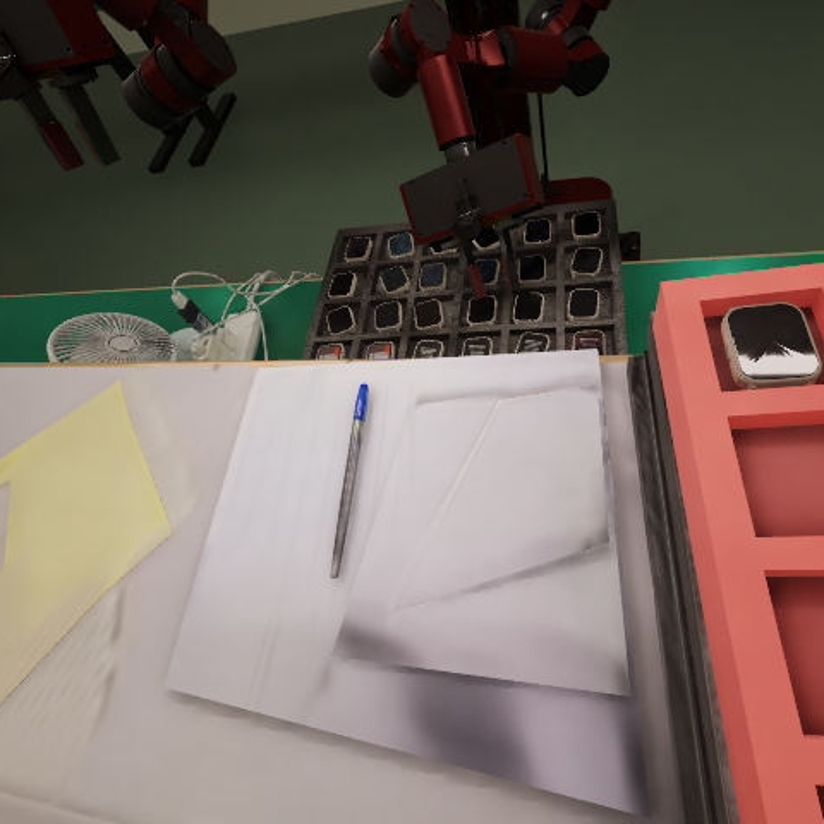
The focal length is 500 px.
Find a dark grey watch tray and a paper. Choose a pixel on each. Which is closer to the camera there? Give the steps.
Dark grey watch tray: pixel (613, 313), depth ≈ 62.4 cm
Paper: pixel (491, 507), depth ≈ 32.8 cm
Depths: 32.8 < 62.4
Closer: paper
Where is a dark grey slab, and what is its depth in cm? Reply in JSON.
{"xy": [728, 812], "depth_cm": 19.8}
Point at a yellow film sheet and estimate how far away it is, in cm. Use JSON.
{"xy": [76, 486], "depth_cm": 43.2}
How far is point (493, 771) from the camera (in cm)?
26.7
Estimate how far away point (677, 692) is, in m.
0.259
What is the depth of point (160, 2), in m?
0.562
